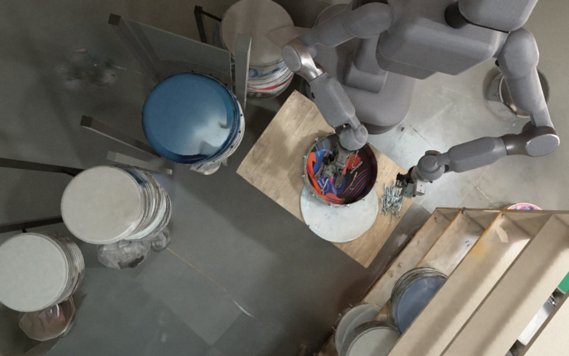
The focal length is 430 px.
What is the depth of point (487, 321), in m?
1.468
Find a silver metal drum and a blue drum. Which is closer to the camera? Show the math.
Silver metal drum: pixel (337, 196), depth ≈ 191.4 cm
Blue drum: pixel (199, 123), depth ≈ 167.7 cm
Compare the depths: 167.7 < 191.4
Closer to the camera: blue drum
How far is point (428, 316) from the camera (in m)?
1.732
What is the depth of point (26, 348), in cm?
200.5
